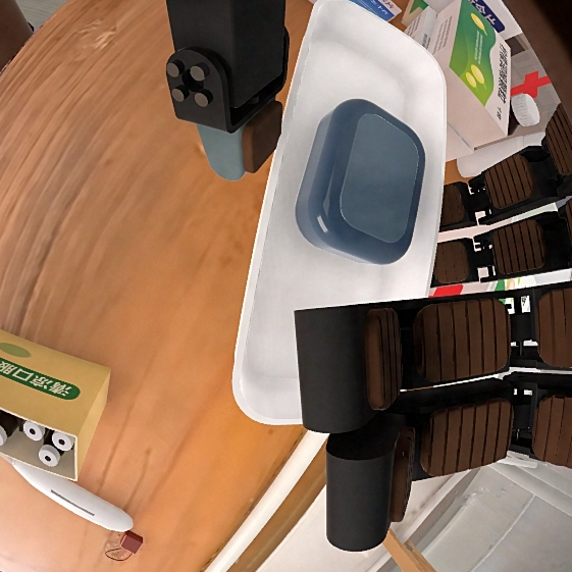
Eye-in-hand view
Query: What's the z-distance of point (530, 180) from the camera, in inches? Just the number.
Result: 3.1
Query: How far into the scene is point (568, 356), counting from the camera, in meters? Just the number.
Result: 0.044
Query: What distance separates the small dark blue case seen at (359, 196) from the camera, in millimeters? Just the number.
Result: 99
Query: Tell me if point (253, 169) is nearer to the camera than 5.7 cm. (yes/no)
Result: no
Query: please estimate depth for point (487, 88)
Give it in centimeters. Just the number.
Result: 16.4
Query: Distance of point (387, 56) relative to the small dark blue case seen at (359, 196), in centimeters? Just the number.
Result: 9.8
